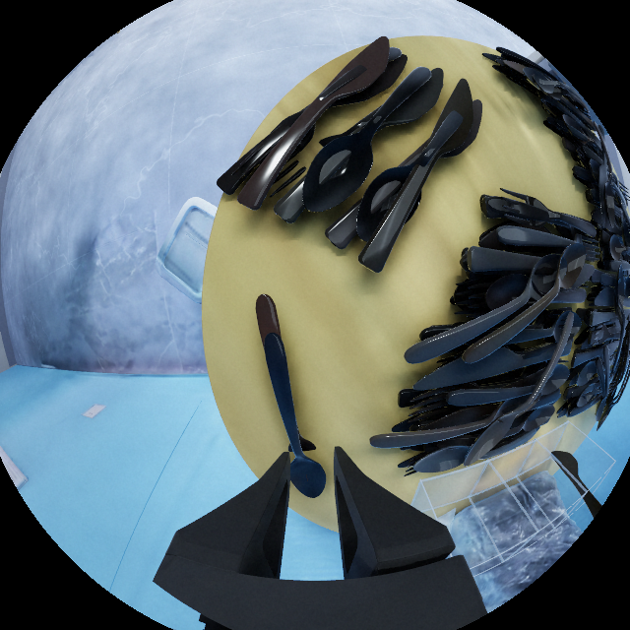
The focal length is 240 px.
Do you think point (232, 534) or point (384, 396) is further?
point (384, 396)

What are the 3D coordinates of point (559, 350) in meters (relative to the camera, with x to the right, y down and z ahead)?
(0.170, 0.025, 0.101)

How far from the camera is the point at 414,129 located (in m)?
0.10

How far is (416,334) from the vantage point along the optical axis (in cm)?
13.0

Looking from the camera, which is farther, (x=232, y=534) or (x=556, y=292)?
(x=556, y=292)

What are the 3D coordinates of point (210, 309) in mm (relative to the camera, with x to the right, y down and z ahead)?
(-61, -3, 128)

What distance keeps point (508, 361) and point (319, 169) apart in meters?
0.16

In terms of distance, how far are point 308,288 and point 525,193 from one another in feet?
0.57

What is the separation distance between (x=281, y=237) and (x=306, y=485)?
0.18m

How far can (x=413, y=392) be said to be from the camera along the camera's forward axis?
13.4cm

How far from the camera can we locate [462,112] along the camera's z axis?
3.51 inches

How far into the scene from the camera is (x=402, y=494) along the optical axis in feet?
0.54

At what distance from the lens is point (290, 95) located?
0.327 ft

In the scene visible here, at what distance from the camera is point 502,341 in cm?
10.1

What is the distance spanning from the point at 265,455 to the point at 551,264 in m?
0.24

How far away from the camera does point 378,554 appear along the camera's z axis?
0.03m

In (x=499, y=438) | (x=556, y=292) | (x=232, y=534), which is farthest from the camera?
(x=499, y=438)
